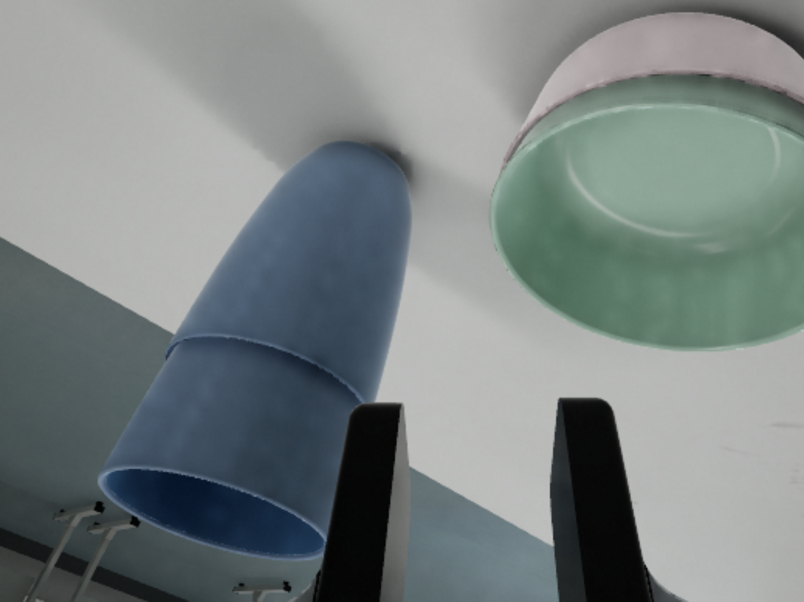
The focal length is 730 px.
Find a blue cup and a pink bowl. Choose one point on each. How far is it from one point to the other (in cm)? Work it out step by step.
Blue cup: pixel (344, 276), depth ≈ 26.0 cm
Pink bowl: pixel (600, 59), depth ≈ 22.0 cm
Gap in the image plane ≈ 10.8 cm
Depth gap = 26.0 - 22.0 = 4.0 cm
Straight-line distance = √(gap in the image plane² + depth gap²) = √(10.8² + 4.0²) = 11.5 cm
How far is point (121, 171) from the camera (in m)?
0.364
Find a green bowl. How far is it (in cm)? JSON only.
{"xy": [643, 175], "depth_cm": 26.7}
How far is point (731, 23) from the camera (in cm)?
22.2
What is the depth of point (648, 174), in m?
0.265
